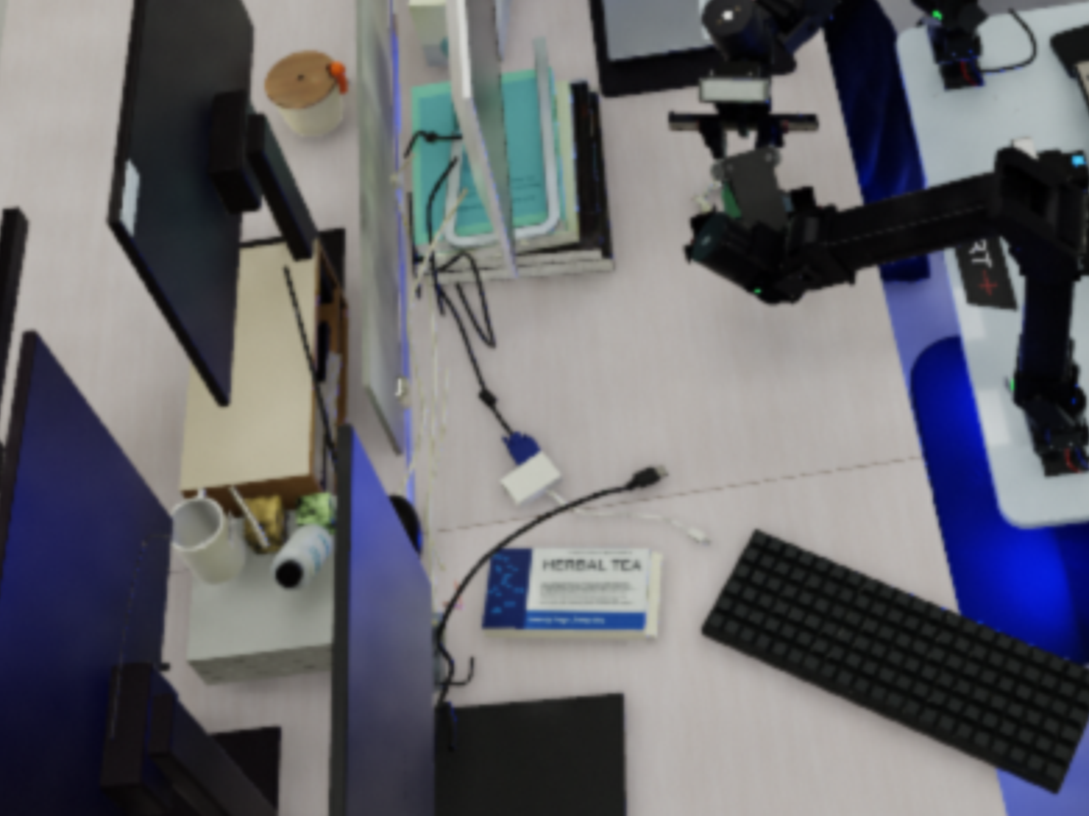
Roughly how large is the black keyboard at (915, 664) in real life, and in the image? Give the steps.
True size: about 40.4 cm
Edges: (724, 582), (1083, 736)
Size in pixels = sqrt((1083 - 724)^2 + (736 - 582)^2) = 391 px
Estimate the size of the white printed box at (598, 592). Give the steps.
True size: about 19.3 cm
Edges: (487, 591), (659, 594)
Size in pixels = sqrt((659 - 487)^2 + (594 - 591)^2) = 172 px
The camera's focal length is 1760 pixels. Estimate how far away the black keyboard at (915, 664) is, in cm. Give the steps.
Distance = focal length * true size / size in pixels = 1760 * 40.4 / 391 = 181.9 cm
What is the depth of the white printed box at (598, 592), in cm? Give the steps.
Distance = focal length * true size / size in pixels = 1760 * 19.3 / 172 = 197.5 cm
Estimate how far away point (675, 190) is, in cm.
228.5
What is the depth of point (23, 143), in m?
2.504
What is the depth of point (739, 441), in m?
2.058
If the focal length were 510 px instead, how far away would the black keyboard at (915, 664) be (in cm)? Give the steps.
Distance = focal length * true size / size in pixels = 510 * 40.4 / 391 = 52.7 cm
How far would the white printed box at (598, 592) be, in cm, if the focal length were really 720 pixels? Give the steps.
Distance = focal length * true size / size in pixels = 720 * 19.3 / 172 = 80.8 cm
